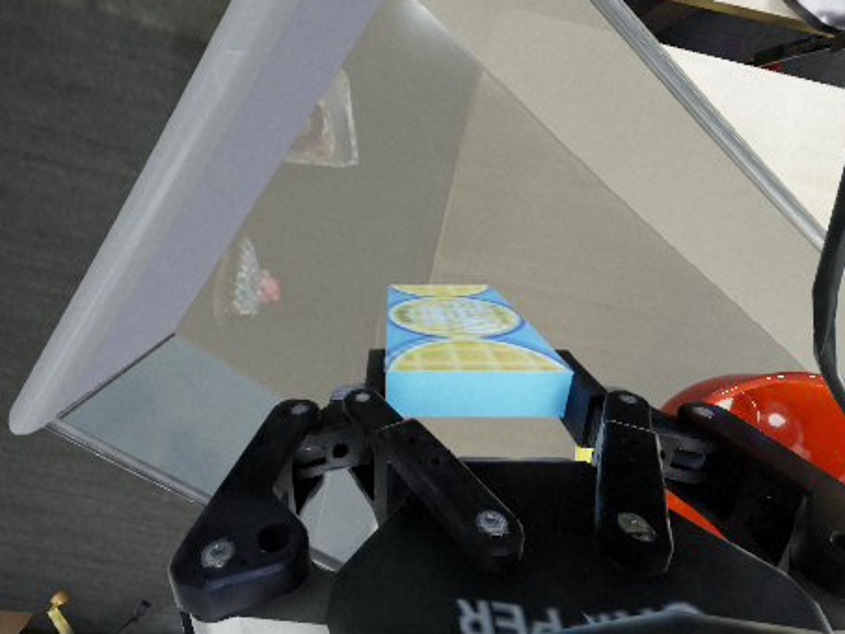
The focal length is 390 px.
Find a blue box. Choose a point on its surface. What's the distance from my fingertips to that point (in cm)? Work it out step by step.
Where the fingertips would meet: at (464, 363), depth ≈ 17.0 cm
Blue box: at (430, 370), depth ≈ 13.9 cm
Forward = object depth - fingertip depth = 13.9 - 17.0 = -3.1 cm
Right of the fingertips ≈ -1.8 cm
Down from the fingertips ≈ 0.0 cm
Total distance = sqrt(forward^2 + right^2 + down^2) = sqrt((-3.1)^2 + (-1.8)^2 + 0.0^2) = 3.6 cm
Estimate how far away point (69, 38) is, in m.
1.091
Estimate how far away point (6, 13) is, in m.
1.071
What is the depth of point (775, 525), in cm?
9.5
